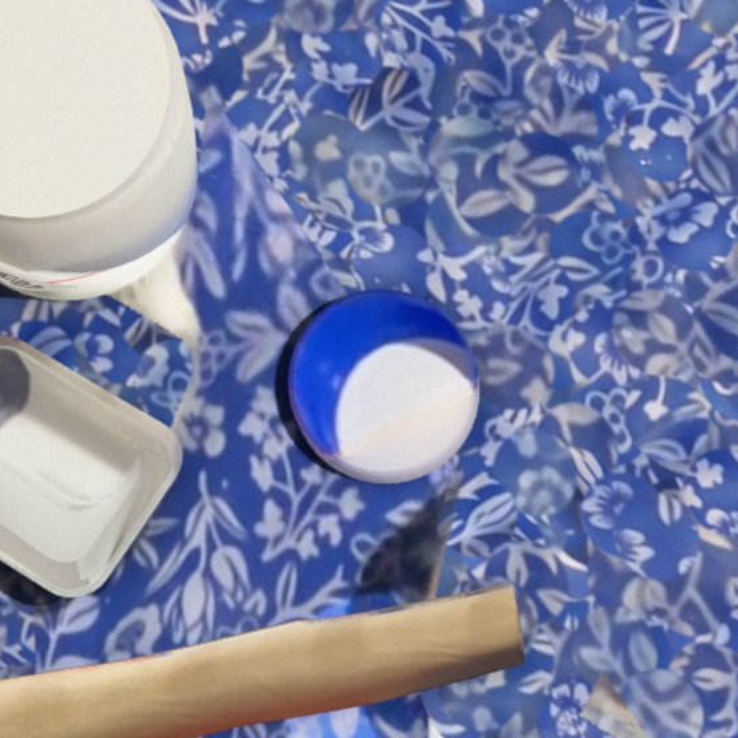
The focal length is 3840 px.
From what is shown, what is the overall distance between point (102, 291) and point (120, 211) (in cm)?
11.1

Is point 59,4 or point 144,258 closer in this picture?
point 59,4

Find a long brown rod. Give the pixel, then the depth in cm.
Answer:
[325,649], 138.0 cm

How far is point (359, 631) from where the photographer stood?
1375 mm

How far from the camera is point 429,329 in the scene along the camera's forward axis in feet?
4.683

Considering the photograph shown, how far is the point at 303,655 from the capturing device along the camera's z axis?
1.381 meters

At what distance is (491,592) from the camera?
1.372m

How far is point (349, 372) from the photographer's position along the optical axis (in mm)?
1425

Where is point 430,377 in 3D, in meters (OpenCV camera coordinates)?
(0.023, 0.003, 1.424)

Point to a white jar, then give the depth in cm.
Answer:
(85, 158), 130.9 cm

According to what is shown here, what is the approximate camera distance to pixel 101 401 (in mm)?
1412

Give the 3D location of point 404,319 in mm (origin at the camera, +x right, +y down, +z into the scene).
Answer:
(13, -19, 1428)

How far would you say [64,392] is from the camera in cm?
143.0

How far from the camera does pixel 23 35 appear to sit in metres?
1.317

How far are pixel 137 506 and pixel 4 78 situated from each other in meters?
0.184

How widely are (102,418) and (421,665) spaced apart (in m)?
0.153

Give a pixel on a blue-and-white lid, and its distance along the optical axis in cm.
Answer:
(355,405), 142.3 cm

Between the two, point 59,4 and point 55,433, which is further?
point 55,433

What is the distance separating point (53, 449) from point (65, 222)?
0.140m
